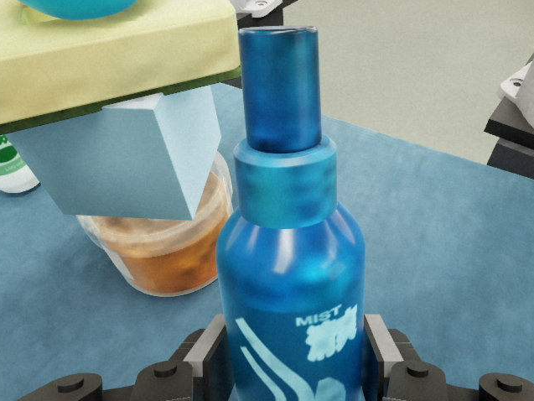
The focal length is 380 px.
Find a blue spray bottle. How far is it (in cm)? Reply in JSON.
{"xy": [298, 294], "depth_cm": 8.8}
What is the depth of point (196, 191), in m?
0.204
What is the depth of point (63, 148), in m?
0.168
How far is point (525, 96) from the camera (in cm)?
35.3
